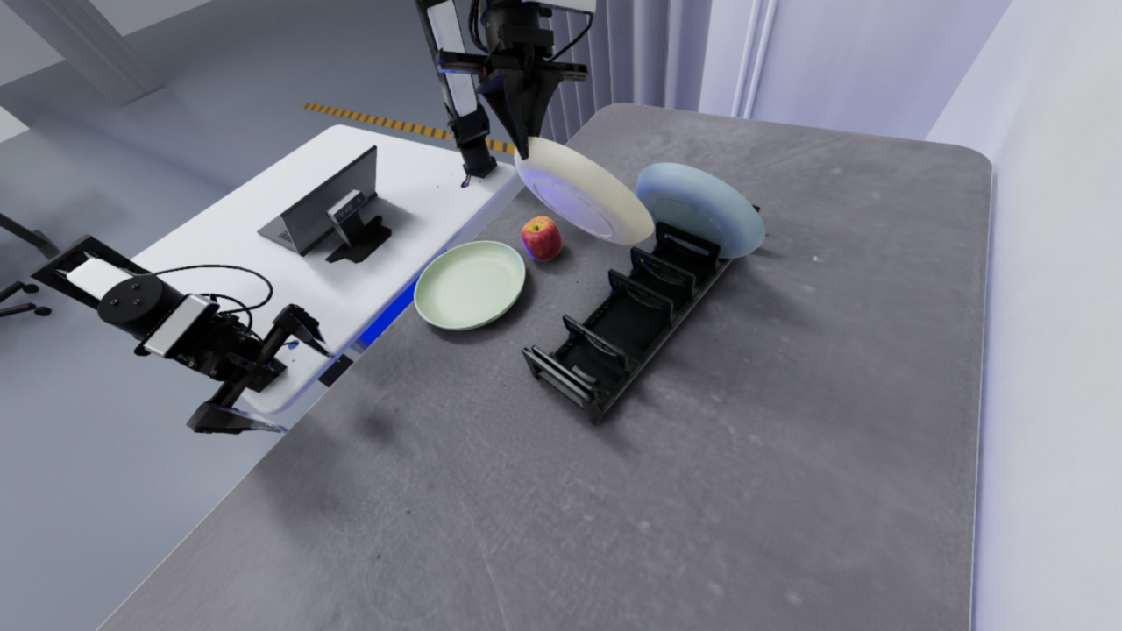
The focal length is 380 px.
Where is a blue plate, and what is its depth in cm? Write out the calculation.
Location: (663, 189)
Endpoints: (638, 177), (763, 240)
Size in pixels = √((763 - 638)² + (240 - 177)²) = 140 px
Actual size ≈ 18.5 cm
Distance = focal length × actual size / size in pixels = 380 × 18.5 / 140 = 50.2 cm
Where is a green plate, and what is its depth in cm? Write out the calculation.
Location: (485, 280)
Endpoints: (418, 311), (522, 259)
Size in pixels = √((522 - 418)² + (311 - 259)²) = 116 px
Actual size ≈ 19.5 cm
Distance = focal length × actual size / size in pixels = 380 × 19.5 / 116 = 63.9 cm
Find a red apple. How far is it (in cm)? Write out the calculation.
Location: (545, 245)
Endpoints: (532, 219), (551, 258)
Size in pixels = √((551 - 532)² + (258 - 219)²) = 43 px
Actual size ≈ 7.5 cm
Distance = focal length × actual size / size in pixels = 380 × 7.5 / 43 = 66.3 cm
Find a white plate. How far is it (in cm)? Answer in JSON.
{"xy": [610, 198], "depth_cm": 39.1}
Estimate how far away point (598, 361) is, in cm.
53.3
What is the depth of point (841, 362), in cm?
48.4
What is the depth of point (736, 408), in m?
0.47
